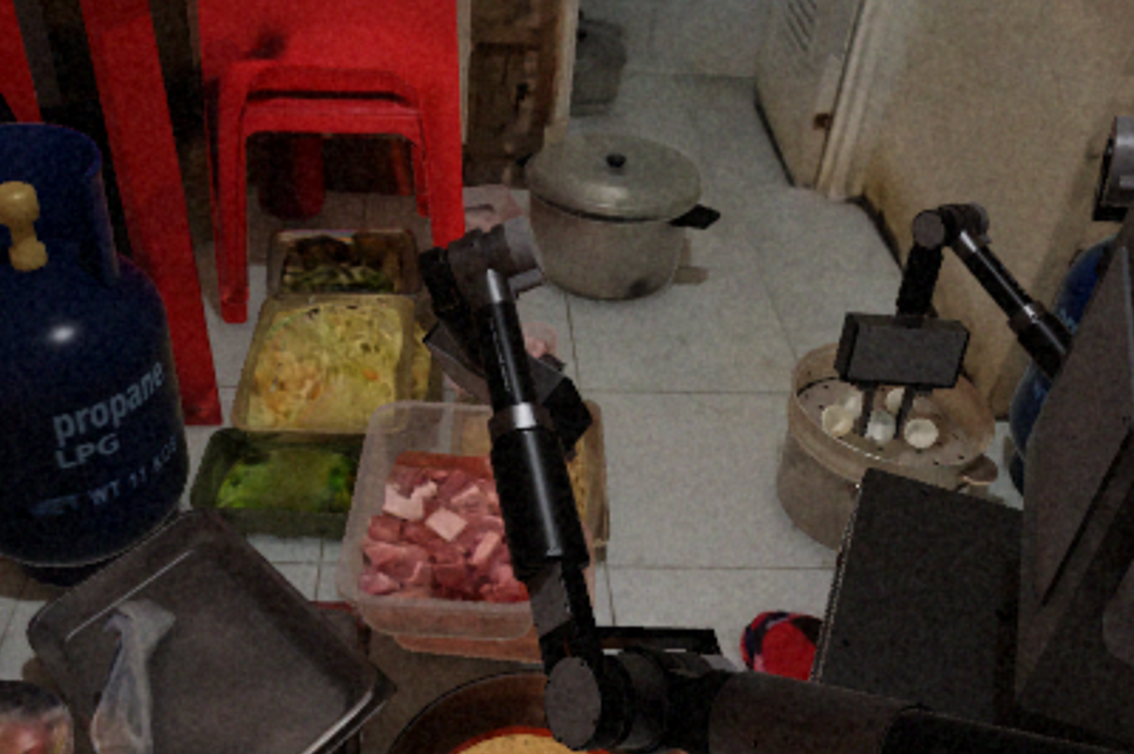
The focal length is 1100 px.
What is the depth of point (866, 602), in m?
1.018
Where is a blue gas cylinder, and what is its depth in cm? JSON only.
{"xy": [41, 375], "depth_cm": 124.1}
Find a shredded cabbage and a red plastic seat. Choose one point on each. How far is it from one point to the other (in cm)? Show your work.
Shredded cabbage: pixel (327, 378), depth ≈ 166.3 cm
Red plastic seat: pixel (293, 1), depth ≈ 162.9 cm
Offset in the image plane ≈ 56.3 cm
Depth offset = 166.3 − 162.9 = 3.4 cm
Total distance = √(offset in the image plane² + depth offset²) = √(56.3² + 3.4²) = 56.4 cm
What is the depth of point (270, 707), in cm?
124.9
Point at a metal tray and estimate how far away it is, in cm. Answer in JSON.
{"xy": [216, 710], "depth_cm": 125.2}
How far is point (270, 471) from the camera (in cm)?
158.1
